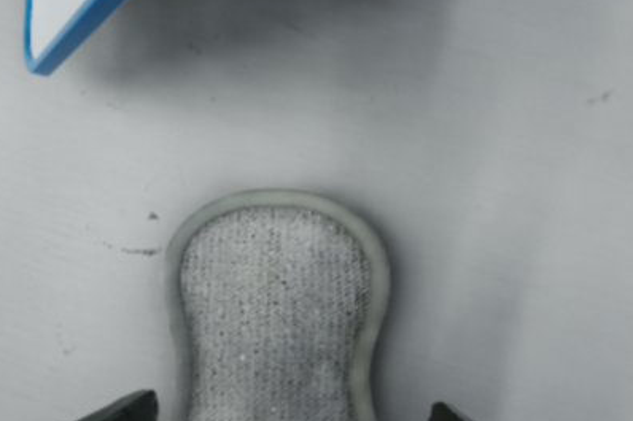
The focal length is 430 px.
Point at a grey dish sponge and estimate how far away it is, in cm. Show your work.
Location: (291, 308)
Opposite edges: (172, 401), (372, 405)
Size in the image = √((372 − 172)² + (405 − 401)²) = 200 px
True size ≈ 7.9 cm
Distance = focal length × true size / size in the image = 430 × 7.9 / 200 = 17.0 cm
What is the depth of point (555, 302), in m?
0.189
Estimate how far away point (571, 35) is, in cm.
19.1
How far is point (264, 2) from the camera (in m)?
0.193
